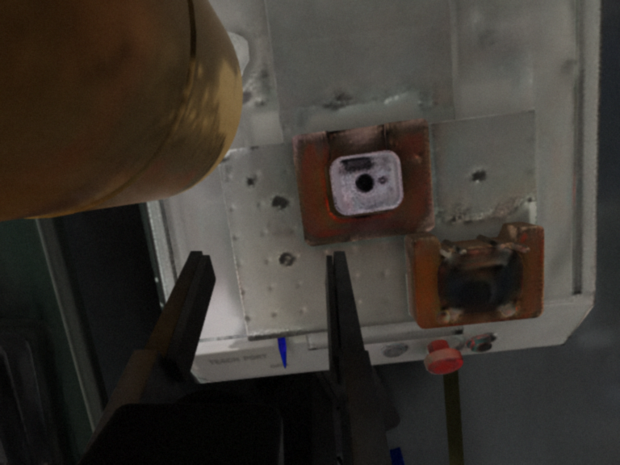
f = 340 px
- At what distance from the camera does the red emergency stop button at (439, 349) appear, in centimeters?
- Maybe 29.1 cm.
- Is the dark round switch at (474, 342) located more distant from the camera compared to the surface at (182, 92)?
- Yes
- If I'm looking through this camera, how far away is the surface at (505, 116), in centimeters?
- It's roughly 21.7 cm from the lens.
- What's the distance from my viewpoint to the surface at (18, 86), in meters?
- Depth: 0.031 m.
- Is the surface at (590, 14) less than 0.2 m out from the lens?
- No
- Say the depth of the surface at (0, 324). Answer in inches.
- About 11.6 in from the camera.
